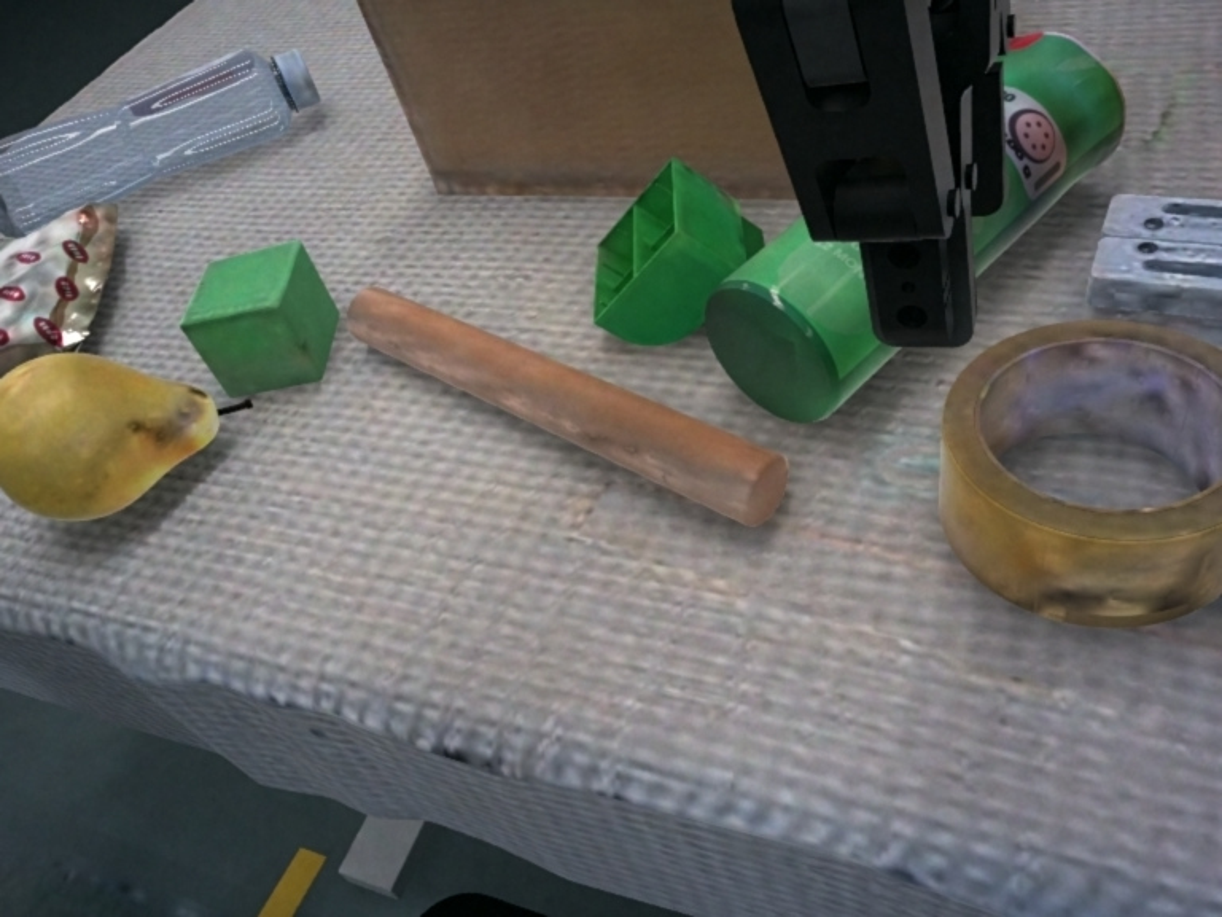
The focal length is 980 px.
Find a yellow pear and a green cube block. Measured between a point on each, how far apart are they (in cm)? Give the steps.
Yellow pear: pixel (93, 416), depth ~ 41.9 cm
Green cube block: pixel (274, 338), depth ~ 47.6 cm
Gap across the image ~ 7.1 cm
Depth gap = 47.6 - 41.9 = 5.7 cm
Straight-line distance = sqrt(gap across the image**2 + depth gap**2) = sqrt(7.1**2 + 5.7**2) = 9.1 cm
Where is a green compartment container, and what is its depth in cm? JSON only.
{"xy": [677, 242], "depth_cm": 41.6}
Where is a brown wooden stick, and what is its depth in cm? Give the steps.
Position in the image: (599, 421)
Edge pixels: (551, 432), (579, 370)
Size in pixels = sqrt((579 - 551)**2 + (432 - 370)**2) = 68 px
Real size ~ 2.9 cm
Depth = focal length * real size / size in pixels = 980 * 2.9 / 68 = 41.8 cm
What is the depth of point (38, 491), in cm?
41.5
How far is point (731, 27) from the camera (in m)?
0.46
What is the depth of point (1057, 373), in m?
0.35
